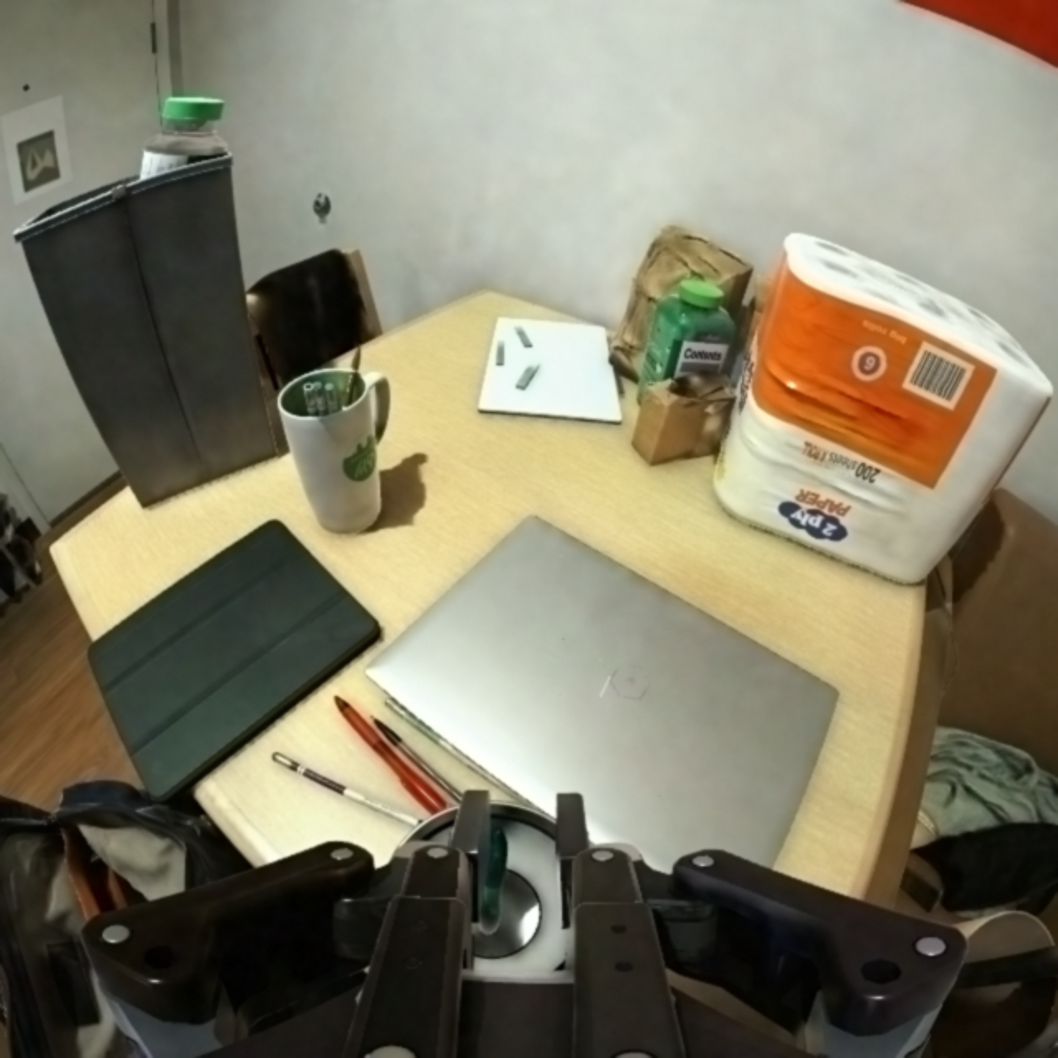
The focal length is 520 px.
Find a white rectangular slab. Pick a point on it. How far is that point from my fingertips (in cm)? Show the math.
Where the fingertips would meet: pixel (523, 827), depth ~ 13.0 cm
White rectangular slab: pixel (576, 356), depth ~ 78.5 cm
Forward = object depth - fingertip depth = 78.5 - 13.0 = 65.5 cm
Right of the fingertips ~ 7.5 cm
Down from the fingertips ~ -35.2 cm
Total distance = sqrt(forward**2 + right**2 + down**2) = sqrt(65.5**2 + 7.5**2 + (-35.2)**2) = 74.7 cm
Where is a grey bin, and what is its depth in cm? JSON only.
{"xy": [141, 367], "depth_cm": 40.9}
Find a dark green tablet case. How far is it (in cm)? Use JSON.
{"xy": [263, 653], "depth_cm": 39.8}
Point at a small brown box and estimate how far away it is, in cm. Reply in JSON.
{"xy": [662, 422], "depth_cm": 57.3}
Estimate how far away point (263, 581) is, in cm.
45.0
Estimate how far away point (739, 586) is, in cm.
50.3
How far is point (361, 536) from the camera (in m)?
0.51
